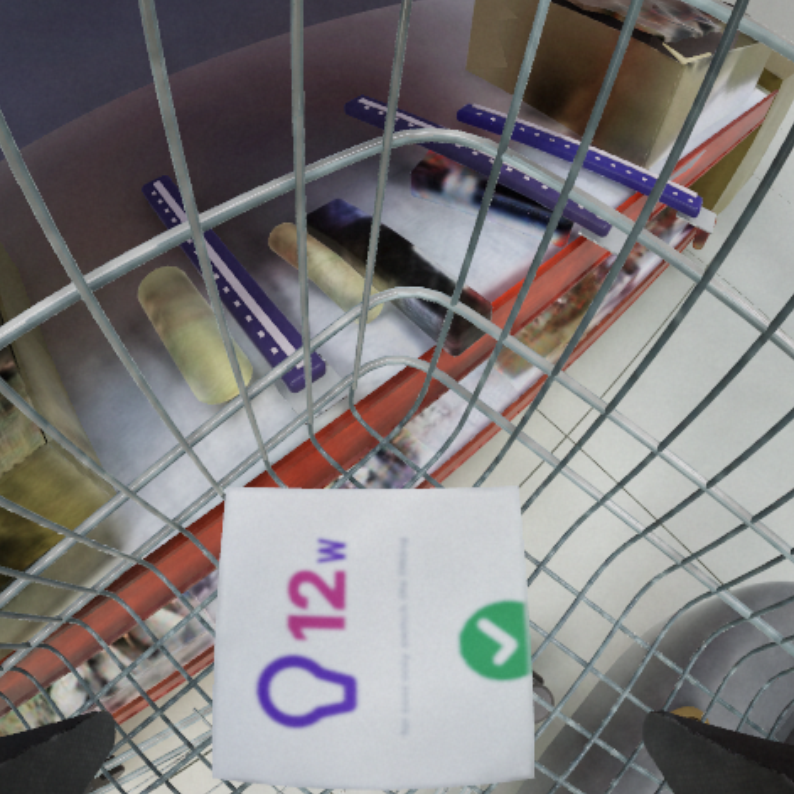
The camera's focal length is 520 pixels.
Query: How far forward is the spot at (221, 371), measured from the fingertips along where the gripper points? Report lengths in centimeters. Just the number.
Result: 20.7
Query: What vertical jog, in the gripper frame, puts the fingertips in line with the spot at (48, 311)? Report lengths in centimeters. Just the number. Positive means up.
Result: 7.4
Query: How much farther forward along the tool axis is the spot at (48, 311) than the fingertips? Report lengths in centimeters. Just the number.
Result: 1.2
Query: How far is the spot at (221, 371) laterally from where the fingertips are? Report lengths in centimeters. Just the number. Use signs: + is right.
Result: -9.0
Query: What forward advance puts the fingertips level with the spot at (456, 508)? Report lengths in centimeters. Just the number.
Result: 3.3
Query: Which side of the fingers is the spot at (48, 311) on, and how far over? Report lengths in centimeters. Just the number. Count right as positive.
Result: -6.9
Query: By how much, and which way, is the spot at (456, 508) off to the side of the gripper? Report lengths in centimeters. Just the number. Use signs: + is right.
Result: 1.7
